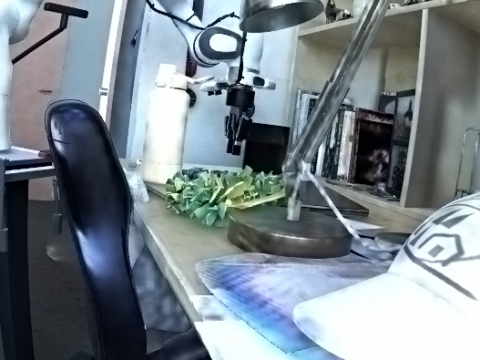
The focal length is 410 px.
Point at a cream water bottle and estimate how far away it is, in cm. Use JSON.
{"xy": [172, 119], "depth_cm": 85.3}
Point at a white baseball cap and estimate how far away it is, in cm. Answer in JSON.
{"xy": [416, 321], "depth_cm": 23.5}
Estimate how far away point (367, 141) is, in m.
1.152
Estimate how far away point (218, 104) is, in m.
1.415
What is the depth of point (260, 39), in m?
1.046
